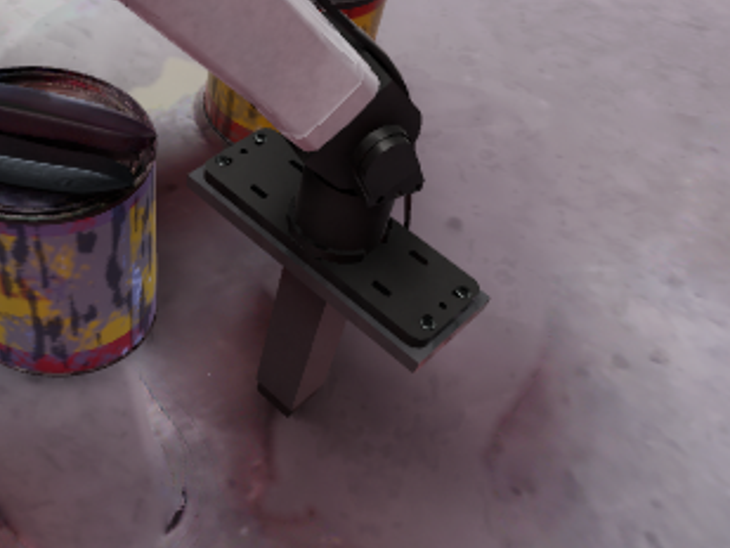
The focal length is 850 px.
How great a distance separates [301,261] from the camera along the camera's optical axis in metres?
0.567

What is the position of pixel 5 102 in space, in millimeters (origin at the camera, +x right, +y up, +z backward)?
(-256, 123, -584)

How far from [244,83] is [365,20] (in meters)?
0.458

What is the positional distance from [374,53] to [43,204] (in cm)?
25.6

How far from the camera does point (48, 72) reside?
650 mm

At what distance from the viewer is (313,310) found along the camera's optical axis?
2.018 ft

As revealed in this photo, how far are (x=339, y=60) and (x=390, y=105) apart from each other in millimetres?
52

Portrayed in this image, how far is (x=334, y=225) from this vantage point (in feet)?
1.769

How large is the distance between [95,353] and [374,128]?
0.351 meters

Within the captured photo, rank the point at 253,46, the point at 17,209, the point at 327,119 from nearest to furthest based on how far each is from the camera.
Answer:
the point at 253,46, the point at 327,119, the point at 17,209

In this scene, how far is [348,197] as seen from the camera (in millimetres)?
520

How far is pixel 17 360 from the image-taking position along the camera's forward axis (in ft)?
2.229

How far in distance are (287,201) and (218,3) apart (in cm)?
24.2

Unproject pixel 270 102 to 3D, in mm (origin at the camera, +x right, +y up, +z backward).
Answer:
(-46, 83, -414)

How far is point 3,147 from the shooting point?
1.877 ft

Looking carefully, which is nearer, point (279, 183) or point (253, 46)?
point (253, 46)

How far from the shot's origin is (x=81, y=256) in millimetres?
595

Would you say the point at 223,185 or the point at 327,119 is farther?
the point at 223,185

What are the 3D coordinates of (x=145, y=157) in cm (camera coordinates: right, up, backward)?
(-16.1, 8.6, -61.1)

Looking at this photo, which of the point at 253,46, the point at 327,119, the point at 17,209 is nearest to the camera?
the point at 253,46

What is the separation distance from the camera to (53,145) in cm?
60.2

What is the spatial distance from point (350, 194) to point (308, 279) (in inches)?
2.97

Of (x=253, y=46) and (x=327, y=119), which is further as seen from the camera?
(x=327, y=119)
